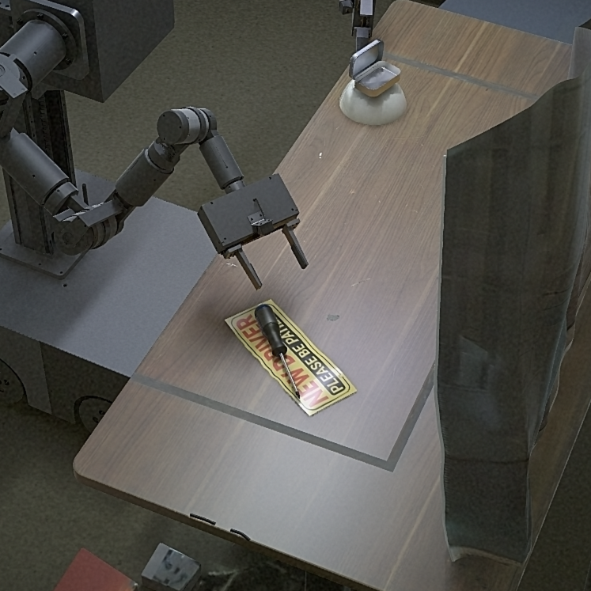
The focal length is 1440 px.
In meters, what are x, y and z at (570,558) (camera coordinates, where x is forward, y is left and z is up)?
(3.288, -0.627, -0.602)

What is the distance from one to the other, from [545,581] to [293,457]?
3.575ft

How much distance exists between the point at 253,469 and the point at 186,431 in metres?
0.139

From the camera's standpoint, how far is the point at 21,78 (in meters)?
2.619

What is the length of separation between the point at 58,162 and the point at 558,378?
54.82 inches

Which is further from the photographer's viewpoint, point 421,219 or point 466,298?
point 421,219

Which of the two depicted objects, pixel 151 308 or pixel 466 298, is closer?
pixel 466 298

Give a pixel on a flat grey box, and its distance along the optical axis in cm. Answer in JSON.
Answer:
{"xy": [368, 58], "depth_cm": 298.6}

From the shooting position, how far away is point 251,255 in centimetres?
272.0

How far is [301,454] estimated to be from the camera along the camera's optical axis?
7.868ft

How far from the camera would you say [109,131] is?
14.127ft

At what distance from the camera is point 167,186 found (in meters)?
4.142

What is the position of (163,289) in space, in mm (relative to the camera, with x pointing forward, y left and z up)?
(3400, 312, 15)

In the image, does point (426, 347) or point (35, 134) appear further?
point (35, 134)

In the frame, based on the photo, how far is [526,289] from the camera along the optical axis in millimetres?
1825

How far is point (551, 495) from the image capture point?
7.701 ft

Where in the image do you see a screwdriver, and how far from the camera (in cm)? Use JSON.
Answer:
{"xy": [272, 333], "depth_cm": 254.4}

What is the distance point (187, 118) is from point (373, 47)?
63.2 centimetres

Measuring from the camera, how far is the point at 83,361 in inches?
128.12
